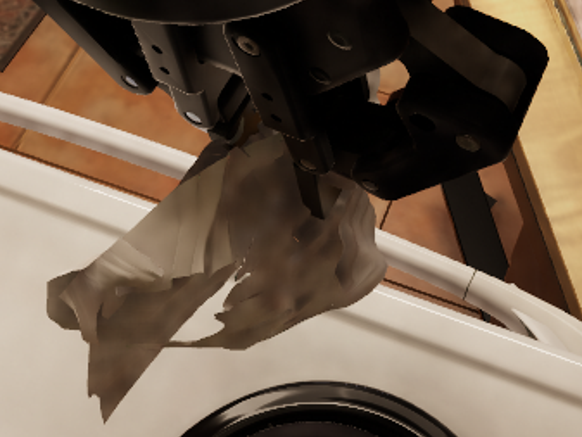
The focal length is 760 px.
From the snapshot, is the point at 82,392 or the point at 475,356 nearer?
the point at 475,356

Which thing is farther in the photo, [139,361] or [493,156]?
[139,361]

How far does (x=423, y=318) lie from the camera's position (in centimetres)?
37.8

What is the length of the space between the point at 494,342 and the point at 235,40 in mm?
263

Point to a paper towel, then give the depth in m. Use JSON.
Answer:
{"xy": [133, 277], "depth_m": 0.210}

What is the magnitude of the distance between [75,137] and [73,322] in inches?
12.80

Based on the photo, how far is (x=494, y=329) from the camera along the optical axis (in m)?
0.372

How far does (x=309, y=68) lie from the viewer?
15.6cm

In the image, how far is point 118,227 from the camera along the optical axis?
1.371ft

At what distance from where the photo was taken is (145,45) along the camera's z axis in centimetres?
17.4

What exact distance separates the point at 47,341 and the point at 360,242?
20.8cm

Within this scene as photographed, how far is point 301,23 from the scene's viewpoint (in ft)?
0.468

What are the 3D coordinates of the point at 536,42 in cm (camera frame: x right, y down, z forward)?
(5.0, -3.6, 14.8)

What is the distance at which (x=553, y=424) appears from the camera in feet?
1.170

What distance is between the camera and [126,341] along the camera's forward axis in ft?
0.799

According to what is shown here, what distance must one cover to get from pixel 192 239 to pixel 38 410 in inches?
8.68

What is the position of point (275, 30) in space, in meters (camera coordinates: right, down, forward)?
(-0.003, -0.036, 0.146)

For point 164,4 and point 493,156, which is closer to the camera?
point 164,4
